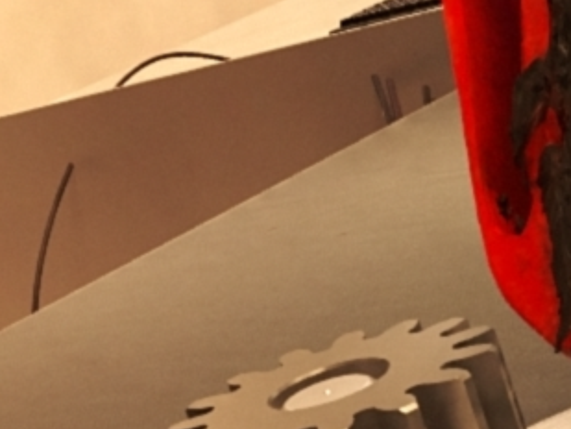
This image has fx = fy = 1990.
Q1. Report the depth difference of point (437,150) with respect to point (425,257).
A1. Point (437,150) is farther from the camera than point (425,257) by 12.1 centimeters.

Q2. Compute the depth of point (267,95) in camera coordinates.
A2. The image puts point (267,95) at a depth of 168.0 centimeters.

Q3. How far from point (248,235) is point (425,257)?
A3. The distance of point (425,257) from point (248,235) is about 9.9 centimeters.

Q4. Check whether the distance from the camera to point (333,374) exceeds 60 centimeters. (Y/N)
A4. N.

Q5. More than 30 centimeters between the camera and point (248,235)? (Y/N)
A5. Y.

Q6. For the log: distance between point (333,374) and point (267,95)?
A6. Between point (333,374) and point (267,95), the distance is 143.5 centimeters.

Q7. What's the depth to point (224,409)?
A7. Point (224,409) appears at a camera distance of 24.6 centimeters.

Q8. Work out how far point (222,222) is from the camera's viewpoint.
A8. Point (222,222) sits 56.4 centimeters from the camera.

